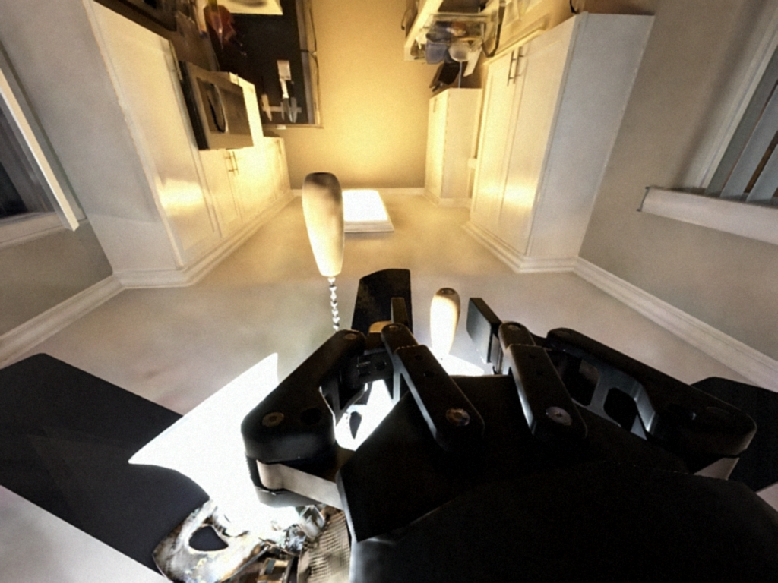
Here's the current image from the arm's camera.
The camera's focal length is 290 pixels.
<question>In the robot's wrist image, does the tool tip move up or down to aim at the point at 113,489? Reply in plain English.</question>
<answer>It has to go down to point at the point at 113,489.</answer>
<question>gripper-frame offset to the point at 271,537 in centimeters? Reply in plain English.</question>
<answer>14.5 centimeters left, 26.1 centimeters down and 3.0 centimeters forward to get there.</answer>
<question>Left or right of the gripper: the point at 113,489? Reply in plain English.</question>
<answer>My answer: left.</answer>
<question>how far away is the point at 113,489 from the camera in this shot
(in centimeters) Reply in plain English.</question>
<answer>I'd estimate 33.1 centimeters.</answer>
<question>Before grasping, in my camera's picture, do I need to go up or down to point straight at the point at 105,535? Reply in plain English.</question>
<answer>Go down to aim at the point at 105,535.</answer>
<question>How far is it, along the gripper's heading, from the fingertips to the point at 105,535 in centimeters? Reply in plain English.</question>
<answer>Something like 4.3 centimeters.</answer>
<question>For the next grasp on the point at 105,535, shift left or shift right? Reply in plain English.</question>
<answer>From what I can see, left.</answer>
